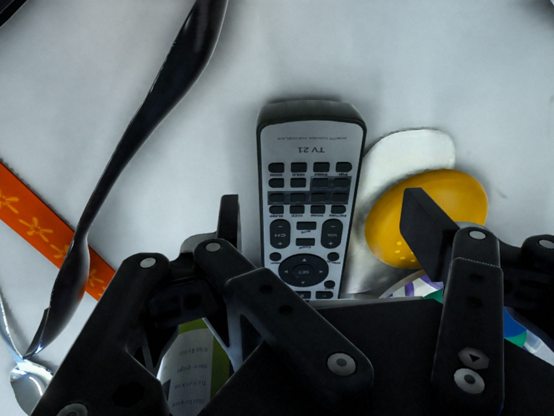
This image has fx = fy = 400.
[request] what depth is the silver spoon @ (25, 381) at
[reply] 12.8 inches
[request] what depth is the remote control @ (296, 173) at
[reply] 7.4 inches
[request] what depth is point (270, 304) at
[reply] 3.6 inches
